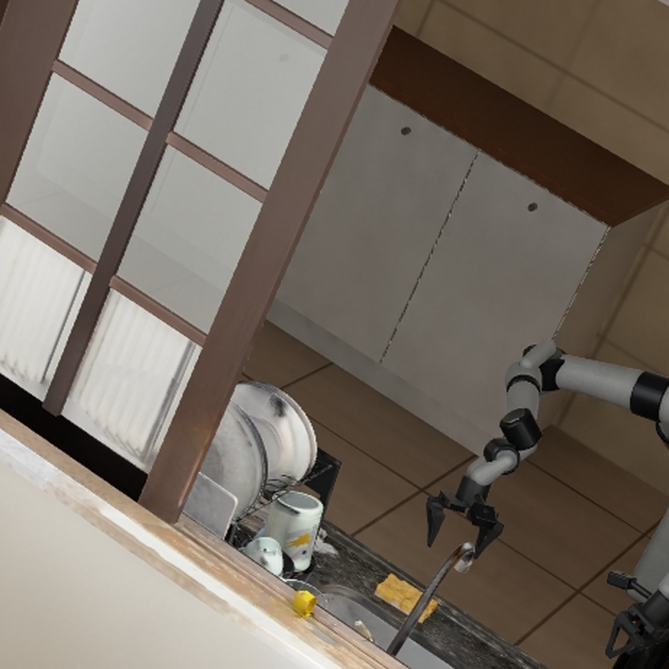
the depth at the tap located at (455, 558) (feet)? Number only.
11.9

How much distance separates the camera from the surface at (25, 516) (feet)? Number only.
12.2

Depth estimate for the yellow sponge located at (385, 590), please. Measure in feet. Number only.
13.7

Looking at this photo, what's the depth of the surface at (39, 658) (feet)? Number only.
12.3

